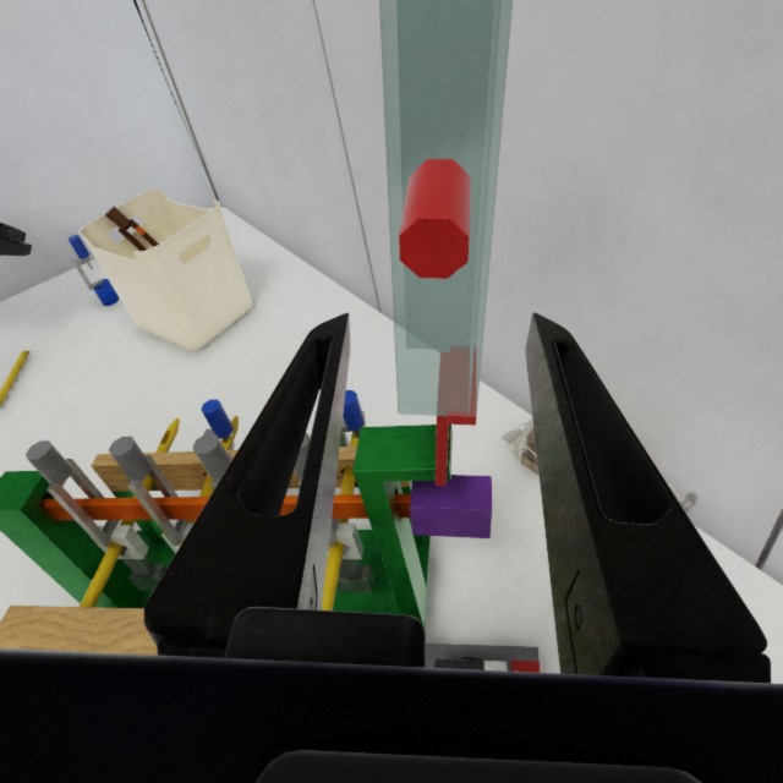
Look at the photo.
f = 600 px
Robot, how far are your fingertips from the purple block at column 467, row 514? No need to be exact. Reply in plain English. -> Distance from the fingertips to the purple block at column 467, row 514: 17 centimeters.
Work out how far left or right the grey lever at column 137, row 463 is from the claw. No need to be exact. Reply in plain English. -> Measured left/right from the fingertips, the grey lever at column 137, row 463 sits 14 centimeters to the left.
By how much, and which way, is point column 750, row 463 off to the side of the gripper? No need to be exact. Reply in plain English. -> I need to move sideways to line up with point column 750, row 463, and the move is 18 centimeters to the right.
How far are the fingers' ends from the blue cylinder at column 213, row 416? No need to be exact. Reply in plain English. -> From the fingertips, the distance to the blue cylinder at column 213, row 416 comes to 28 centimeters.
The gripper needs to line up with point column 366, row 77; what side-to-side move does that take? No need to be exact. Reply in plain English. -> The lateral move that lines the hand up with point column 366, row 77 is 4 centimeters to the left.
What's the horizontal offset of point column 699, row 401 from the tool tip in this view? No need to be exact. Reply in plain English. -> Seen from the wrist camera, point column 699, row 401 is offset from the fingertips by 16 centimeters to the right.
